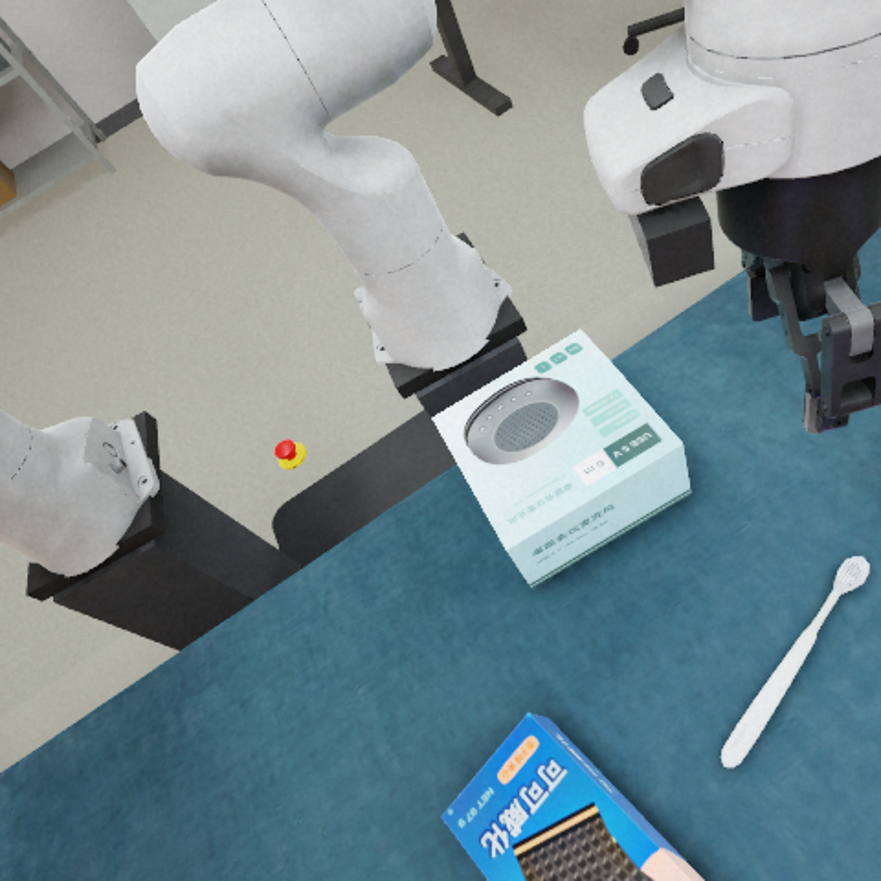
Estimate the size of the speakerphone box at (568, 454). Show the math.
Real size ~ 18.6 cm
Edges: (516, 367), (618, 537)
Size in the image = sqrt((618 - 516)**2 + (537 - 367)**2) = 198 px
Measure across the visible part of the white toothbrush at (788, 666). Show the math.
Real size ~ 19.0 cm
Edges: (723, 763), (863, 557)
Size in the image = sqrt((863 - 723)**2 + (763 - 557)**2) = 249 px
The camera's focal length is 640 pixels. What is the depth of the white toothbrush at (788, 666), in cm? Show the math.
Depth = focal length * real size / size in the image = 640 * 19.0 / 249 = 48.8 cm
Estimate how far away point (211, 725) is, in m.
0.616
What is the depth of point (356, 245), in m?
0.628
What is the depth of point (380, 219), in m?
0.605
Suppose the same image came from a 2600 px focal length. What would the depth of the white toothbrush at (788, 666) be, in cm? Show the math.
Depth = focal length * real size / size in the image = 2600 * 19.0 / 249 = 198.4 cm
